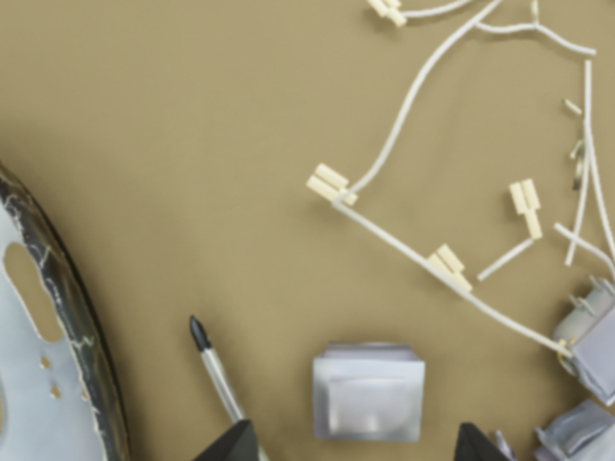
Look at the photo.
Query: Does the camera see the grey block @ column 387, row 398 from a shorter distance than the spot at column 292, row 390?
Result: yep
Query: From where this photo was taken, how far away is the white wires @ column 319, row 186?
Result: 4.8 inches
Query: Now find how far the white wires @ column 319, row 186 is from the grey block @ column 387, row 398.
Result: 2.4 inches
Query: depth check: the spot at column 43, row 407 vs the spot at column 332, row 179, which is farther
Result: the spot at column 43, row 407
